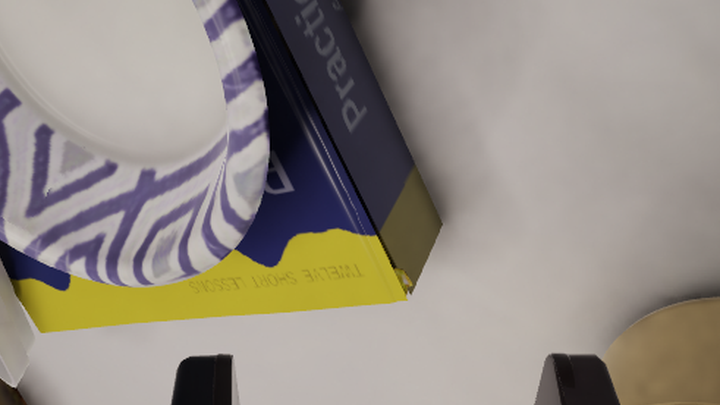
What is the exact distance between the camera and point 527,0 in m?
0.238

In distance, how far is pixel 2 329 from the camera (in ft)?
1.137

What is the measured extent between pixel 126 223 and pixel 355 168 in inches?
2.84

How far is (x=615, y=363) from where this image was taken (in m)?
0.263

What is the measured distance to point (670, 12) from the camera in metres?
0.223

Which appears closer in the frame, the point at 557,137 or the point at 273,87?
the point at 273,87

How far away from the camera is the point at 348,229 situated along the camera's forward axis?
253 mm

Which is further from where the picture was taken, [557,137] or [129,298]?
[129,298]

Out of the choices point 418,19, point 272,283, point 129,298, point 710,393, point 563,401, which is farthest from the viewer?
point 129,298

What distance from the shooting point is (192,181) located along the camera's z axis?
9.87 inches

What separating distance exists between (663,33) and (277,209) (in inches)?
4.66

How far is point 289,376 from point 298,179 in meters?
0.156

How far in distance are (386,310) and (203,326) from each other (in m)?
0.102

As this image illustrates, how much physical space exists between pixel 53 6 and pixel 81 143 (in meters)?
0.046

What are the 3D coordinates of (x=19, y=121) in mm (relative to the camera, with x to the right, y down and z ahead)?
(-111, -27, 276)

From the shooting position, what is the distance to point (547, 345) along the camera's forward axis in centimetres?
30.5

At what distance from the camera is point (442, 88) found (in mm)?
265

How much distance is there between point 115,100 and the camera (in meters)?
0.264

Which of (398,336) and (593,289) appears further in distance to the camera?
(398,336)

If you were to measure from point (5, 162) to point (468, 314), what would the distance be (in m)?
0.167

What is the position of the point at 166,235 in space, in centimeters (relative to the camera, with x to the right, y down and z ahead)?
(-5.5, 0.9, 24.4)

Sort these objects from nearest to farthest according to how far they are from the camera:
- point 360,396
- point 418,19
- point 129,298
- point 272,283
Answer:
point 418,19 < point 272,283 < point 129,298 < point 360,396

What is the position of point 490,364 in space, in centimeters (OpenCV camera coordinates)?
(4.8, 6.0, 32.2)
